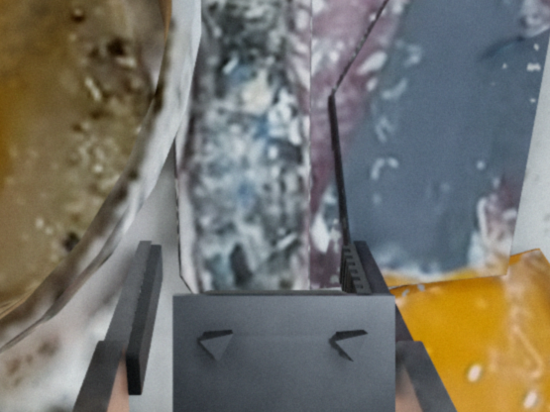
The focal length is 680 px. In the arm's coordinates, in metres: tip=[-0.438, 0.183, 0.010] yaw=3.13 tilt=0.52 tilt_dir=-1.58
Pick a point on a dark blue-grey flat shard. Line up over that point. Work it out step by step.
Dark blue-grey flat shard: pixel (417, 68)
Going straight down, the gripper lands at: (250, 261)
Offset right in the picture ≈ 0.054 m
Offset up in the picture ≈ 0.063 m
Picture right, in the arm's axes = (cos(yaw), sin(yaw)) = (cos(3.13), sin(3.13)) = (-1.000, 0.012)
Picture up, in the arm's axes = (-sin(yaw), cos(yaw)) = (-0.012, -1.000)
Move = offset right × picture right + offset up × picture up = 0.054 × (-1.000, 0.012) + 0.063 × (-0.012, -1.000) = (-0.055, -0.062) m
Goal = tip + move = (-0.438, 0.183) + (-0.055, -0.062) = (-0.493, 0.121) m
Distance to move = √((-0.055)² + (-0.062)²) = 0.083 m
Lined up before the move (within 0.02 m)? 0.083 ≥ 0.02, so no
